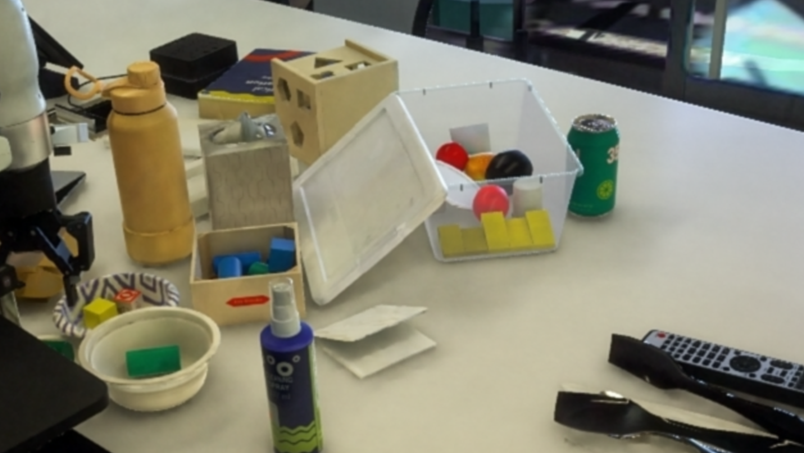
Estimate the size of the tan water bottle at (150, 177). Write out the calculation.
Physical span ≈ 20.3 cm
Edges: (140, 112), (165, 264)
Span in the image = √((165 − 140)² + (264 − 112)²) = 154 px
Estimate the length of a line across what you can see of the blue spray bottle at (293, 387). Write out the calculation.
Physical span ≈ 4.9 cm
Edges: (266, 390), (317, 385)
Span in the image = √((317 − 266)² + (390 − 385)²) = 51 px
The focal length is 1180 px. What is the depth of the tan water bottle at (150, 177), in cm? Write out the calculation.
Distance from the camera = focal length × physical span / span in the image = 1180 × 20.3 / 154 = 155.5 cm
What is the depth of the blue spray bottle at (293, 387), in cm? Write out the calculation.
Distance from the camera = focal length × physical span / span in the image = 1180 × 4.9 / 51 = 113.4 cm
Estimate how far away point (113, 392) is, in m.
1.250
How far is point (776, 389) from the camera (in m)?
1.146
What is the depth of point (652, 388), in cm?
120.3
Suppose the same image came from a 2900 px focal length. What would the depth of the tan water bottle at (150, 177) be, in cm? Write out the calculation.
Distance from the camera = focal length × physical span / span in the image = 2900 × 20.3 / 154 = 382.3 cm
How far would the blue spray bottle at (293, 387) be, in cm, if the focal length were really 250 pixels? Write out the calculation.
Distance from the camera = focal length × physical span / span in the image = 250 × 4.9 / 51 = 24.0 cm
